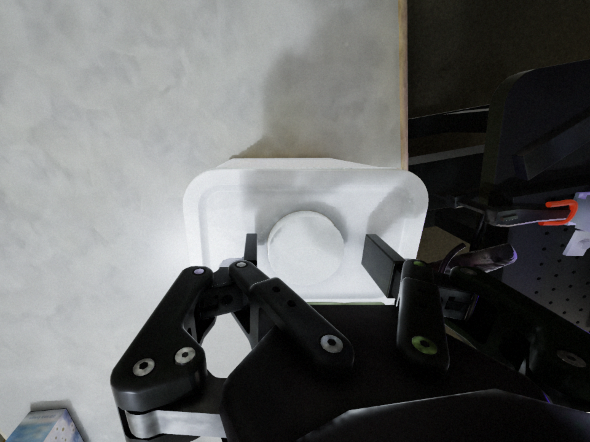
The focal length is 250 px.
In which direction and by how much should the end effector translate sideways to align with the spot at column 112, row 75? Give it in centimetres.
left: 19.6 centimetres
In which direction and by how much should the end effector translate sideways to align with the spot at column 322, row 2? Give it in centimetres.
right: 3.1 centimetres
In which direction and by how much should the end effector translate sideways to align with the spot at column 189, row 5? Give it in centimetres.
left: 10.5 centimetres
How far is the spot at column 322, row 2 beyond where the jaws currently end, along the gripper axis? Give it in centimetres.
about 16.7 centimetres
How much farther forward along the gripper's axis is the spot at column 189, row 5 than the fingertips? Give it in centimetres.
about 16.5 centimetres
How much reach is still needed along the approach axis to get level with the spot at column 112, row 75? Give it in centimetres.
about 16.3 centimetres
